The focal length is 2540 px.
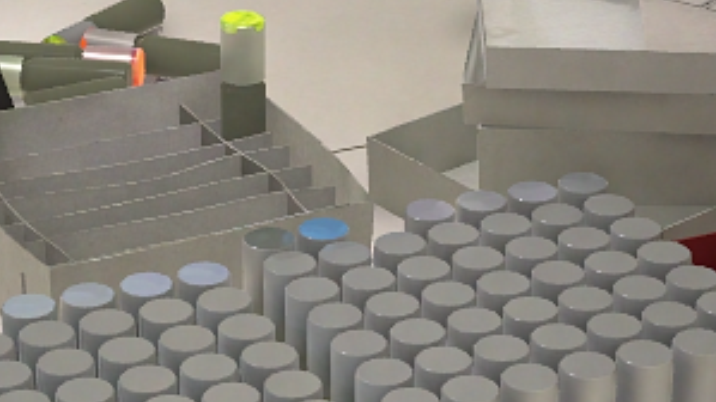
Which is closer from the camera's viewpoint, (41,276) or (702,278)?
(702,278)

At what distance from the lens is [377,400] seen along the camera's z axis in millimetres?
814

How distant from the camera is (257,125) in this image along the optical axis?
1097 millimetres

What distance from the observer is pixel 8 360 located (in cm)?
82.5

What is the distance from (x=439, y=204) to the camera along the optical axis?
932 mm

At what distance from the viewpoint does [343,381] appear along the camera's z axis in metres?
0.835

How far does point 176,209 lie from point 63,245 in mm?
58

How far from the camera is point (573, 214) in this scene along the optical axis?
3.038 feet

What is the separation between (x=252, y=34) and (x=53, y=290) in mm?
175

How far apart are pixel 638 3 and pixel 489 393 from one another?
32.4 cm

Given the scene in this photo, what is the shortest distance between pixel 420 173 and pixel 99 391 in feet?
0.956

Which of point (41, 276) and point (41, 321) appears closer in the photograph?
point (41, 321)

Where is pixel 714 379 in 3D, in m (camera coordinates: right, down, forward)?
(0.117, 0.059, 0.836)

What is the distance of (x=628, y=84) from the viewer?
1000mm

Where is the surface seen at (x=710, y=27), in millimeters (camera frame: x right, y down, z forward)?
(144, -71, 1038)

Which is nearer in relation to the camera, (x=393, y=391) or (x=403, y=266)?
(x=393, y=391)

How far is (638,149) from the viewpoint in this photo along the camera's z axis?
101.8 cm
